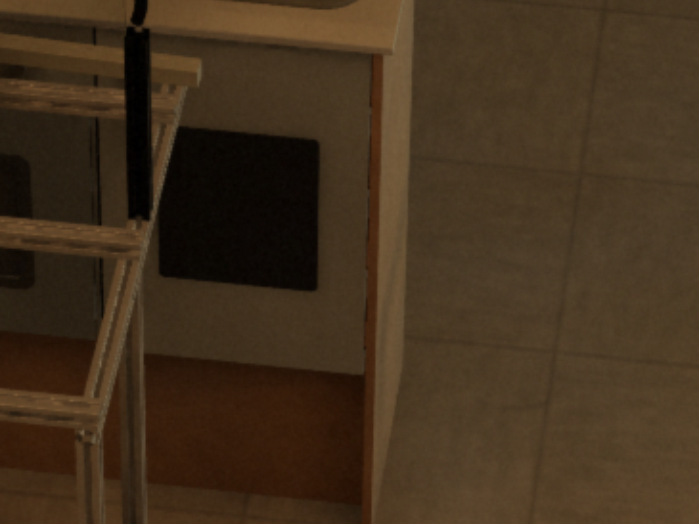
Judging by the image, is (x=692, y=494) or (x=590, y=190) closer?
(x=692, y=494)

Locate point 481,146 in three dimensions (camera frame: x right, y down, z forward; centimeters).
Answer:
(15.2, -13.3, 528.8)

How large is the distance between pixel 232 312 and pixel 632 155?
813mm

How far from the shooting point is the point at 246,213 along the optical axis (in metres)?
4.524

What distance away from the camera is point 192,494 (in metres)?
4.863

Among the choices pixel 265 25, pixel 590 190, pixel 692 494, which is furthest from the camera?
pixel 590 190

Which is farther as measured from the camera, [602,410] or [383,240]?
[602,410]

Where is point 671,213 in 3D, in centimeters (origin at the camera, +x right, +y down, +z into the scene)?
(36.4, -5.5, 520.6)

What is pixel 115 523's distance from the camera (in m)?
4.830

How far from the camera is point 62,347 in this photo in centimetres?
475.6

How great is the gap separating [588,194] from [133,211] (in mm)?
1243

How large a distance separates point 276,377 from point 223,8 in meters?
0.509

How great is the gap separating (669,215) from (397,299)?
48.4 centimetres

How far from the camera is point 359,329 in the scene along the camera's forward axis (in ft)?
15.133

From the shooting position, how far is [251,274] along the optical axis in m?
4.578

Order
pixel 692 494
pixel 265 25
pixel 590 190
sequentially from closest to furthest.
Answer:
1. pixel 265 25
2. pixel 692 494
3. pixel 590 190

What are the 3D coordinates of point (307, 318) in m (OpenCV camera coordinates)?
(-0.042, 0.057, 4.611)

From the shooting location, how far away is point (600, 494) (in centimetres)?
487.2

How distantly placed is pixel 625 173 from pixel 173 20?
1012 mm

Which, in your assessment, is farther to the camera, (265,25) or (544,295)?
(544,295)

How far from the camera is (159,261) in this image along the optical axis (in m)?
4.582

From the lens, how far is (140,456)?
4190mm

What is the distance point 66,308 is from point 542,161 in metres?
0.825
